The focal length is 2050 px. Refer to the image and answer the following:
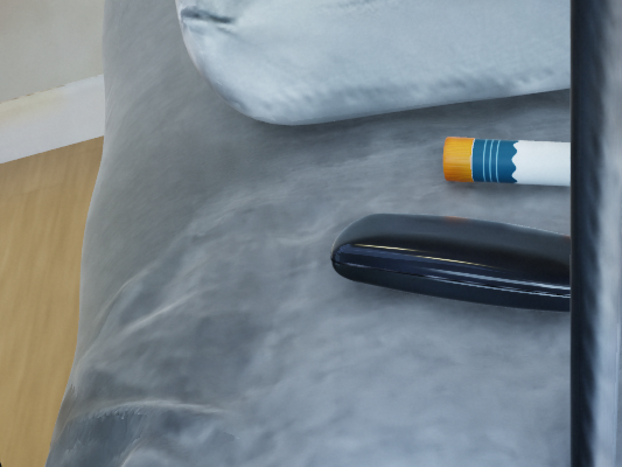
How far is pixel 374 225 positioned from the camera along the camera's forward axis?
46.67 inches

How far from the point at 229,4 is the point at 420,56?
12.9 cm

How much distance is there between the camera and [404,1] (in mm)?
1313

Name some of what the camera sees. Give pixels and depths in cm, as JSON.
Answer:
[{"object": "black glasses case", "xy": [496, 278], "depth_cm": 113.9}, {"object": "glue stick", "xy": [526, 160], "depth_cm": 124.6}]

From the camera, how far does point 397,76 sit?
1.338 metres

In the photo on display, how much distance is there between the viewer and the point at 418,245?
1.157m

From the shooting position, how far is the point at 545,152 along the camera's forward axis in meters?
1.245

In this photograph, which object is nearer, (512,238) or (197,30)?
(512,238)

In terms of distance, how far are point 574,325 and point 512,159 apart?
33.8 centimetres

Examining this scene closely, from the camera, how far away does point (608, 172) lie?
883 mm

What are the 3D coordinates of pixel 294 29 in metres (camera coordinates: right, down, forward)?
(-0.010, -0.130, 1.309)

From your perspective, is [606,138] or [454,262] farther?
[454,262]

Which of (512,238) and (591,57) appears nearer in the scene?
(591,57)

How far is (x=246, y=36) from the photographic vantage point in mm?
1307

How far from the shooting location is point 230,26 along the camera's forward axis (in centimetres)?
130.7

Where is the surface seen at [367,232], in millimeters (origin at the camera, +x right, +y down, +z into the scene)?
(32, 0, 1177)

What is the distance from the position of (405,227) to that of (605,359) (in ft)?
0.906

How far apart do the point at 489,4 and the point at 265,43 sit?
0.146m
